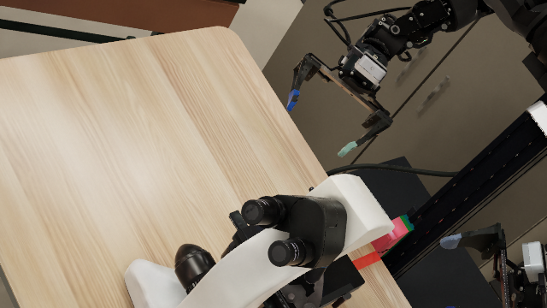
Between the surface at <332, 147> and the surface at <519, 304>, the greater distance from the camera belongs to the surface at <332, 147>.
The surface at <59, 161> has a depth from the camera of 1.23 metres.
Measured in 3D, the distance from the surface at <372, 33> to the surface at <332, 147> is 1.10 metres.
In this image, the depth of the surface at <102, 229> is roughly 1.20 metres.
